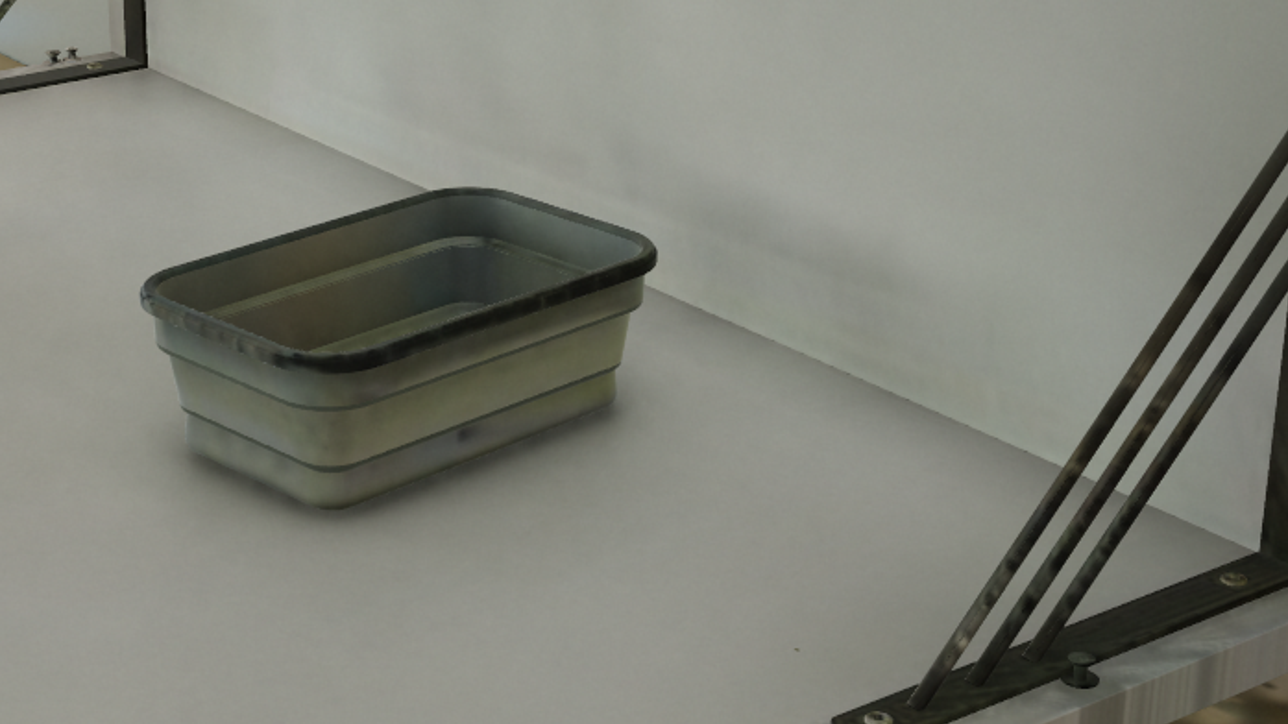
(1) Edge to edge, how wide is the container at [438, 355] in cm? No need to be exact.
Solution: ~17 centimeters
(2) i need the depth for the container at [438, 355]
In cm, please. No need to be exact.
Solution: ~88 centimeters
